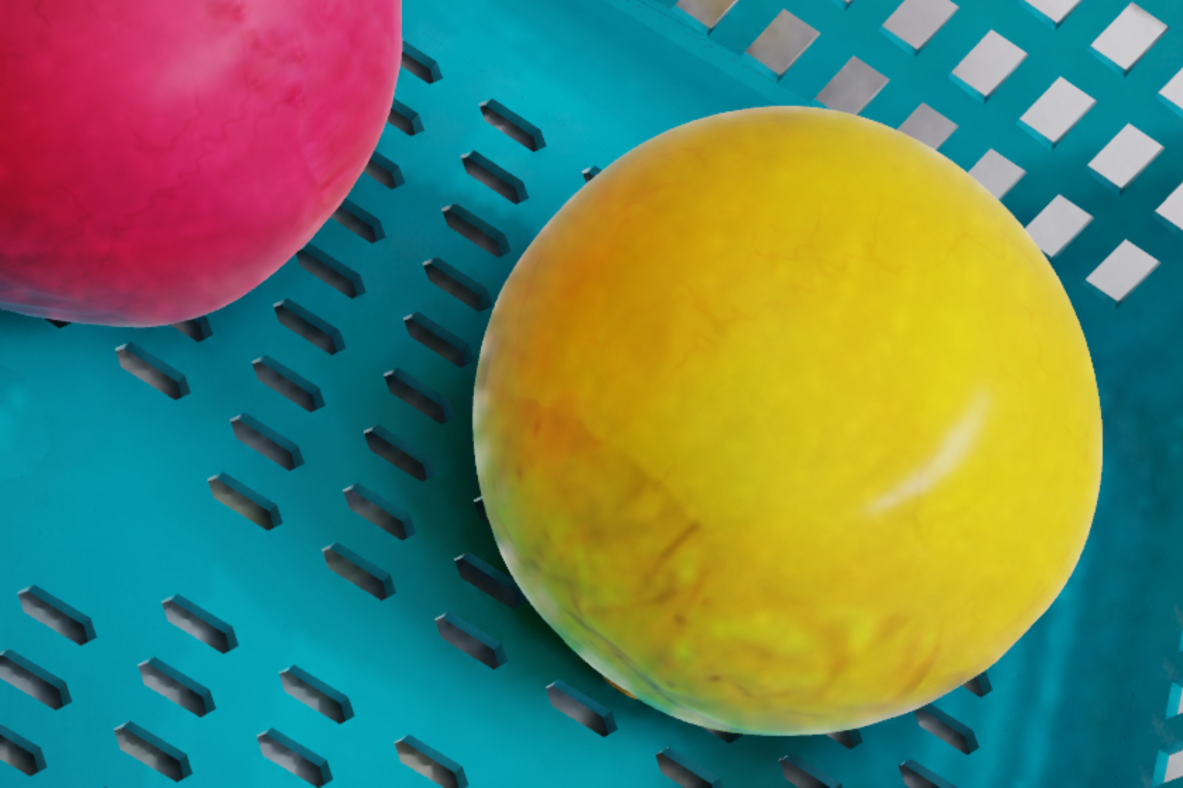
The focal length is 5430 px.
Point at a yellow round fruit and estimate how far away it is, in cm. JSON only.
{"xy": [797, 339], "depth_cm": 56.6}
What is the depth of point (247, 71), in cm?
54.4
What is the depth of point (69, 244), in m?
0.550
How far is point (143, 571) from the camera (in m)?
0.579
